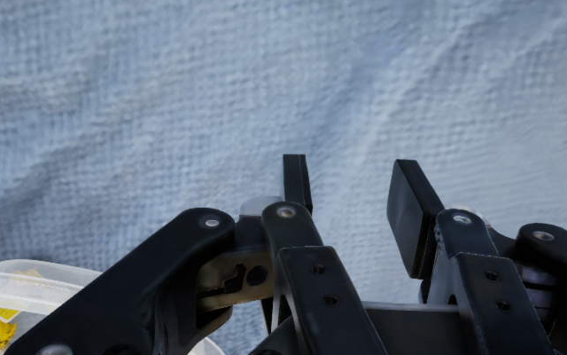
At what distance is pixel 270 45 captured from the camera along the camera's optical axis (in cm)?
22.5

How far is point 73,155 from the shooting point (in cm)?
24.8

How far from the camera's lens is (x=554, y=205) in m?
0.26

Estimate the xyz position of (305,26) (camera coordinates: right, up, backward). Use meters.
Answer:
(0.009, 0.064, -0.221)

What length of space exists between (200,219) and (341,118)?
13.1 cm

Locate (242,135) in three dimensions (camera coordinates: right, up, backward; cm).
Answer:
(-1.9, 2.0, -24.4)

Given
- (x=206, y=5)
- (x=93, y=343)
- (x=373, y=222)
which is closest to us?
(x=93, y=343)

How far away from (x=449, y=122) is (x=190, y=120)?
0.12 meters

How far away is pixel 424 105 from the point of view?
0.23 m

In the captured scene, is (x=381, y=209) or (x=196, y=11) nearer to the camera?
(x=196, y=11)

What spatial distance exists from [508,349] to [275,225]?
0.182 ft

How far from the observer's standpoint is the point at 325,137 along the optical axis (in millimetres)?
244

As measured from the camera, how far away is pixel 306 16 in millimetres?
219

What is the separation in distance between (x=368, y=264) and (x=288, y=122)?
0.09 meters

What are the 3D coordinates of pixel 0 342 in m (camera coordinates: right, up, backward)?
(-0.155, -0.090, -0.286)

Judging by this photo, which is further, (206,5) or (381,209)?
(381,209)

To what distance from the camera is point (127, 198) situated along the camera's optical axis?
10.25 inches

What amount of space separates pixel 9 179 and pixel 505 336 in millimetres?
234

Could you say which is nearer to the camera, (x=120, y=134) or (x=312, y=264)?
(x=312, y=264)

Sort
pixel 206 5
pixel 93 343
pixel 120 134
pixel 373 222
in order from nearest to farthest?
pixel 93 343, pixel 206 5, pixel 120 134, pixel 373 222

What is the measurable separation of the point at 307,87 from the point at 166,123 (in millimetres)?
67

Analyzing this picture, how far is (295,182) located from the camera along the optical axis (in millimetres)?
148

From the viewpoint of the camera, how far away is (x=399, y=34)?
0.22 metres
